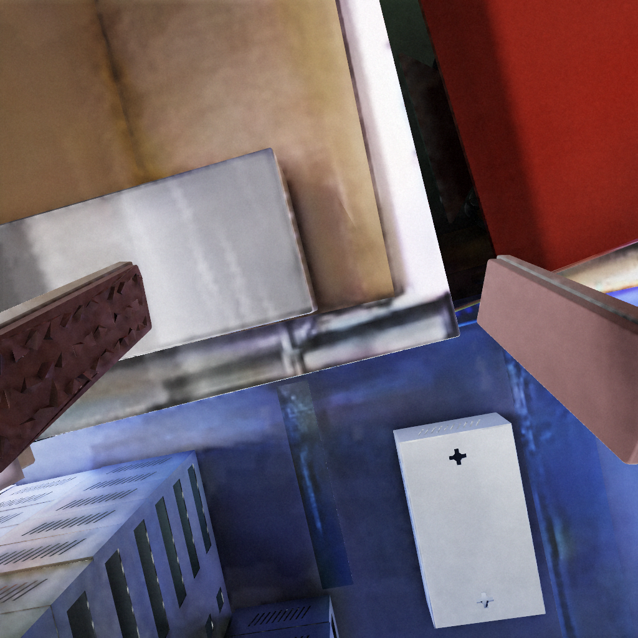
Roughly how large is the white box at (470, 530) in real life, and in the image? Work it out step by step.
Physical size: about 16.9 cm
Opposite edges: (450, 420), (487, 621)
Apparent size = sqrt((487 - 450)^2 + (621 - 420)^2) = 204 px
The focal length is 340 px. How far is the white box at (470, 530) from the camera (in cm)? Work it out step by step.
Depth = focal length * physical size / apparent size = 340 * 16.9 / 204 = 28.2 cm
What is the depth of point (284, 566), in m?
0.324
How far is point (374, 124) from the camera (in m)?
0.187
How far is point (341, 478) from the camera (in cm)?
31.6
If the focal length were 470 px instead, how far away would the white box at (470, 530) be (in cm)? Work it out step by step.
Depth = focal length * physical size / apparent size = 470 * 16.9 / 204 = 38.9 cm
